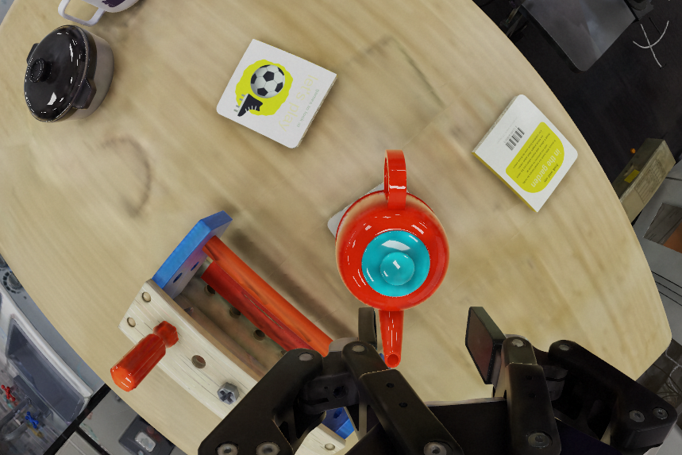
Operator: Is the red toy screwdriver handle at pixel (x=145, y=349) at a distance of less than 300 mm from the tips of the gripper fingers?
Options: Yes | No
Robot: Yes
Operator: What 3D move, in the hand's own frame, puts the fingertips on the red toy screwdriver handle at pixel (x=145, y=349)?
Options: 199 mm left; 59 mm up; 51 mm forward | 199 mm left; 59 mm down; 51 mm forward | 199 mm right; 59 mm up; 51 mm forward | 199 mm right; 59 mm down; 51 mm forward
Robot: 199 mm left; 59 mm down; 51 mm forward
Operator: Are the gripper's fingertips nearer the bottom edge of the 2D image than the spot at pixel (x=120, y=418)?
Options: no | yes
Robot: no
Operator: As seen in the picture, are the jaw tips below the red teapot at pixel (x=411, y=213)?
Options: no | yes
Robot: yes
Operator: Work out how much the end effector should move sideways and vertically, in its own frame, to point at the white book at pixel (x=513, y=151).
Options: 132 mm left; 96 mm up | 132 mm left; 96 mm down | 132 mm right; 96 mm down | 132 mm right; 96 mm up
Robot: 132 mm right; 96 mm up
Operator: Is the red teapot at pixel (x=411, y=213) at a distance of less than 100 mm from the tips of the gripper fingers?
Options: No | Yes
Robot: No
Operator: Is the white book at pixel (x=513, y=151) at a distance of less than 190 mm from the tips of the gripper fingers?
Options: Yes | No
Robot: No
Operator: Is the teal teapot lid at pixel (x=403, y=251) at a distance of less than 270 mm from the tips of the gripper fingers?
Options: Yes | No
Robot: Yes
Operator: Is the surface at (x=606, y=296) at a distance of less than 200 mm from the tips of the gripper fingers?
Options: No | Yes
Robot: No
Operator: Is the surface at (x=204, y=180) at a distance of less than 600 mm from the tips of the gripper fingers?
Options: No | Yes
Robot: Yes
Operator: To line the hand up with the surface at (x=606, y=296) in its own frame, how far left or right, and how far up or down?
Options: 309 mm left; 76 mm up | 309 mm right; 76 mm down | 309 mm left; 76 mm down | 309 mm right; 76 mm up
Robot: 309 mm right; 76 mm down
